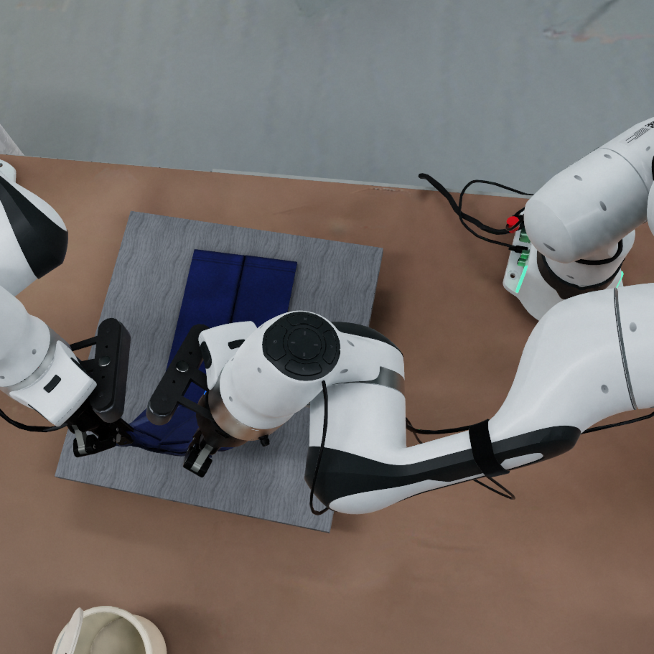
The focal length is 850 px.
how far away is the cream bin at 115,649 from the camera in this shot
1.28 m
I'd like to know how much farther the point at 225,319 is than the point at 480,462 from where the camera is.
0.59 m
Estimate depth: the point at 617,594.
1.27 m
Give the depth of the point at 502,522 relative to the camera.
1.31 m
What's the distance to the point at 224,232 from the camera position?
1.42 m
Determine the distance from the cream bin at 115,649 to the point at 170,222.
0.69 m
